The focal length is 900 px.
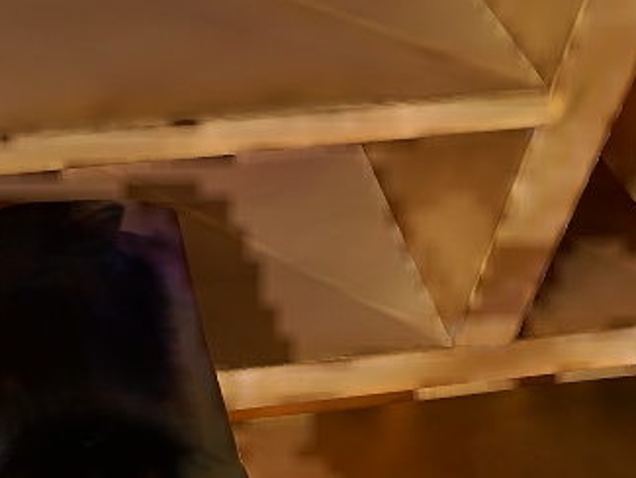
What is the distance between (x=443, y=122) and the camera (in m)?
0.206

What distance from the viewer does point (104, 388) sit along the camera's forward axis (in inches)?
6.98

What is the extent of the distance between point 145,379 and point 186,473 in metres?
0.031

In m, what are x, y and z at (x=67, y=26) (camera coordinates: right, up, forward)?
(-0.059, 0.050, 0.211)

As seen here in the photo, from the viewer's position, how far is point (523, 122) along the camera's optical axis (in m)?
0.212

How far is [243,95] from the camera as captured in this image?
0.196 metres

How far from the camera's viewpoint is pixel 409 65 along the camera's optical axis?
21.1 cm

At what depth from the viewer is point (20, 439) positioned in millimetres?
163

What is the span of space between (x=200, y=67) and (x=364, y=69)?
1.41 inches

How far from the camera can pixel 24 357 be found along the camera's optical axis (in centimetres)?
18.2

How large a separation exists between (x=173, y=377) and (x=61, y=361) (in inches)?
0.94

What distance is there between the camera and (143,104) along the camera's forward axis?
0.624 ft

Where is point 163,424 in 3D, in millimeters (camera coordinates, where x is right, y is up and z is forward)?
(-30, -36, 171)

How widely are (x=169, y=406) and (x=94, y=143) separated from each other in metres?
0.056

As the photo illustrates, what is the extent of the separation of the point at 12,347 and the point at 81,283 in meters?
0.026

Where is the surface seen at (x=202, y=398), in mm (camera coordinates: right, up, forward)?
(-24, -33, 182)

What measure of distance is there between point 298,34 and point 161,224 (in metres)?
0.057

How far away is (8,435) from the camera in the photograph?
0.540 feet
